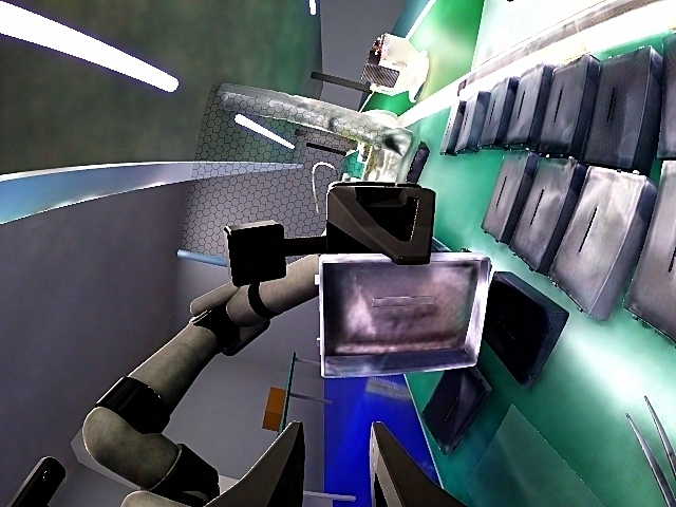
[INFO] pixel <294, 462> distance from viewpoint: 6.1 centimeters
[INFO] distance camera to the tweezers near <637, 433>: 7.7 centimeters
[INFO] straight-line distance pixel <294, 462> to the tweezers near <637, 433>: 14.8 centimeters
[INFO] pixel <652, 237> to pixel <538, 143> straight line: 13.4 centimeters
